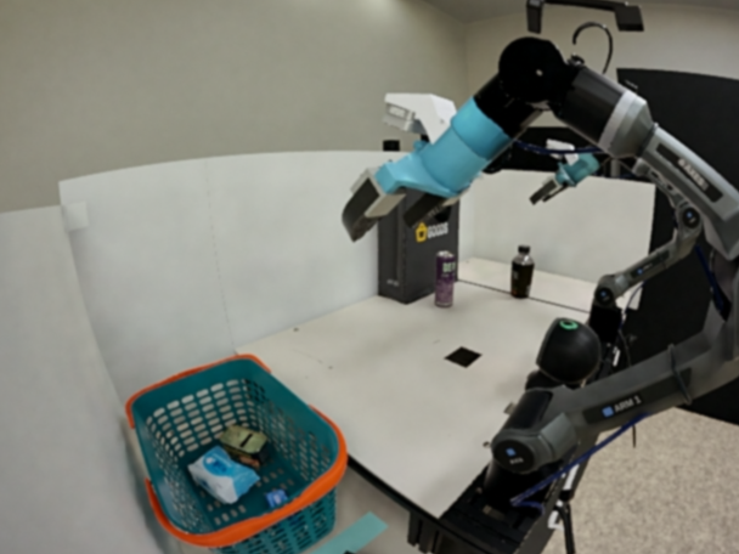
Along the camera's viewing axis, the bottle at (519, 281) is 94.0 centimeters out.
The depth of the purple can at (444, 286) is 91.5 centimeters.
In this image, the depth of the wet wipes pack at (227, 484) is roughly 47.0 centimeters.
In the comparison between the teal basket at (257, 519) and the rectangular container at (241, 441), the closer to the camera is the teal basket.
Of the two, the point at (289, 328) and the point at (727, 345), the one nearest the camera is the point at (727, 345).
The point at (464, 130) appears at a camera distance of 26.9 centimeters.
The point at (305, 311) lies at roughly 88.0 centimeters from the camera.
